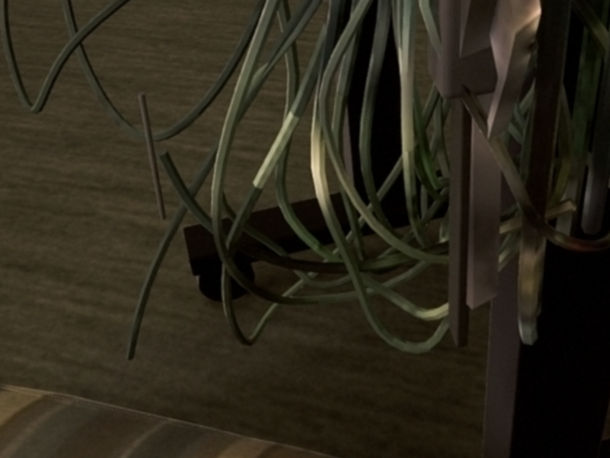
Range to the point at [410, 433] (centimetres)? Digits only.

91.8

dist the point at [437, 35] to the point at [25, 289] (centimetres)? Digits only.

103.6

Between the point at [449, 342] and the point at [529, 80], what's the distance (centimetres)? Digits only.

61.6

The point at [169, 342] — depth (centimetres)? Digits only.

107.0

